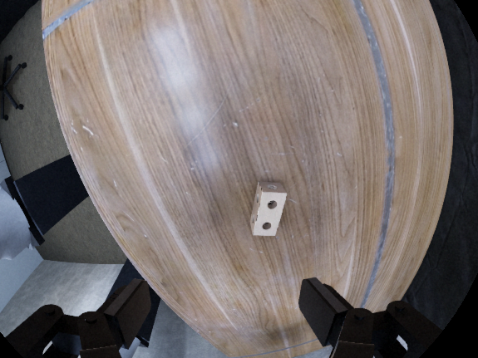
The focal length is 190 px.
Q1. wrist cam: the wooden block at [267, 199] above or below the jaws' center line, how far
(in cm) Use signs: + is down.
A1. -4.1

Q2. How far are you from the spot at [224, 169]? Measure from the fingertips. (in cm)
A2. 15.4

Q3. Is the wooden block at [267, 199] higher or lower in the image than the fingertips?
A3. higher

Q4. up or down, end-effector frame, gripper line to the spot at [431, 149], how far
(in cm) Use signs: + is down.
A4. -10.6

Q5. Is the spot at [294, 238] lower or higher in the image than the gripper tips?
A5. higher

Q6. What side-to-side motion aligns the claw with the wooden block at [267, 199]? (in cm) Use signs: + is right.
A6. +4.9

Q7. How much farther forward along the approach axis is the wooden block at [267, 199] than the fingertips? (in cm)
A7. 11.5

